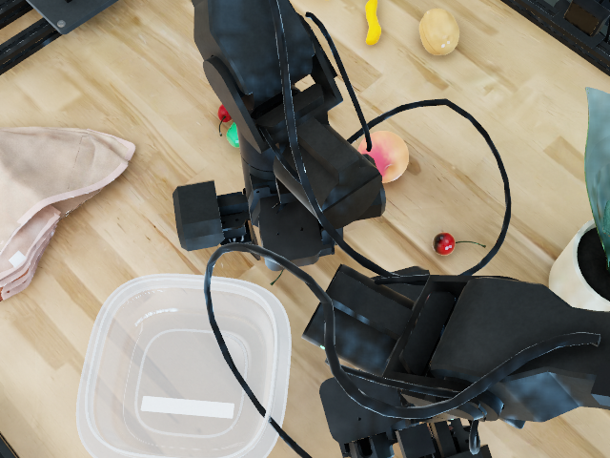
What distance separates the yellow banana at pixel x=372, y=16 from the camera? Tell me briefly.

865mm or so.

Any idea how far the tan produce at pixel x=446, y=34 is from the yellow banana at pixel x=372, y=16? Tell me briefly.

Straight line: 95mm.

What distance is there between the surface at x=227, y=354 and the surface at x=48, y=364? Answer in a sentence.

It's about 184mm.

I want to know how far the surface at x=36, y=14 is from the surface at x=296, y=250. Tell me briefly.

Around 506mm.

